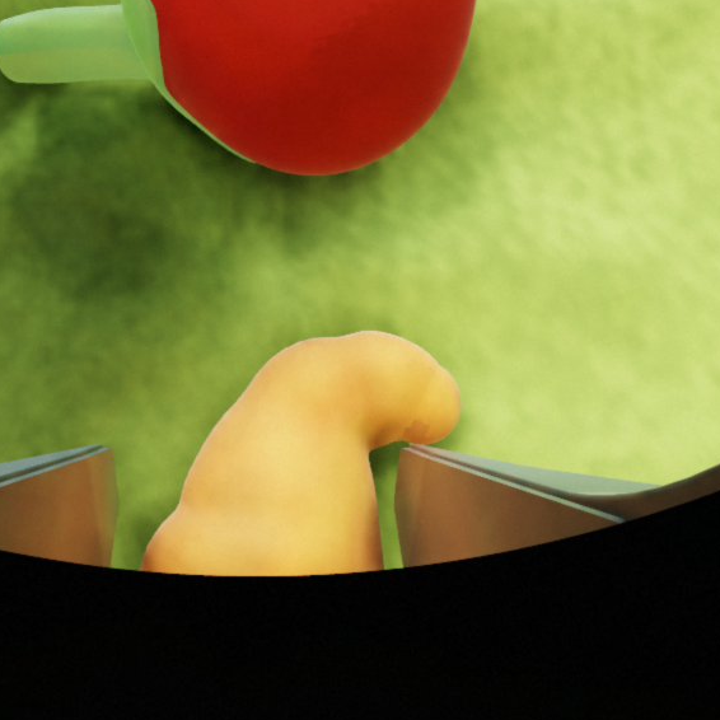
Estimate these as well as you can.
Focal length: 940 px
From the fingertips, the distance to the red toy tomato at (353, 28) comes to 6cm.
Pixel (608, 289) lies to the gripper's right.
